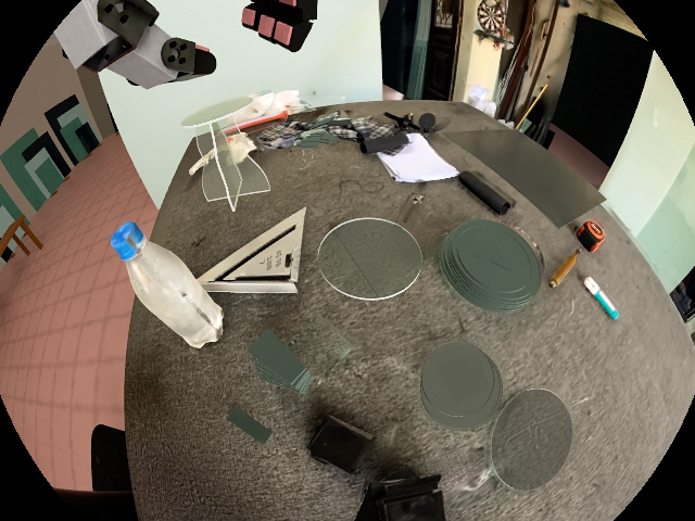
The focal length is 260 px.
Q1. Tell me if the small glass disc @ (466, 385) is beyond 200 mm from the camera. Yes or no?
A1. yes

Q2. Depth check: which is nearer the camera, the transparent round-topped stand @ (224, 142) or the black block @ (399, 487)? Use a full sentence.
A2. Measured from the camera, the closer of the transparent round-topped stand @ (224, 142) and the black block @ (399, 487) is the black block.

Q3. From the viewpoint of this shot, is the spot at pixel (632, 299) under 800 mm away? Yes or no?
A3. yes

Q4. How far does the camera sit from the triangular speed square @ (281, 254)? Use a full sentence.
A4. As far as I can tell, the triangular speed square @ (281, 254) is 412 mm from the camera.

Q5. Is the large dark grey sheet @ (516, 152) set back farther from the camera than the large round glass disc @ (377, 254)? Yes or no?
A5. yes

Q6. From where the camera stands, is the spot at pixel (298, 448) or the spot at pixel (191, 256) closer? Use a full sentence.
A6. Between the spot at pixel (298, 448) and the spot at pixel (191, 256), the lens is nearest to the spot at pixel (298, 448).

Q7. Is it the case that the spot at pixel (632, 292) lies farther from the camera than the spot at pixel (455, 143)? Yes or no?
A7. no

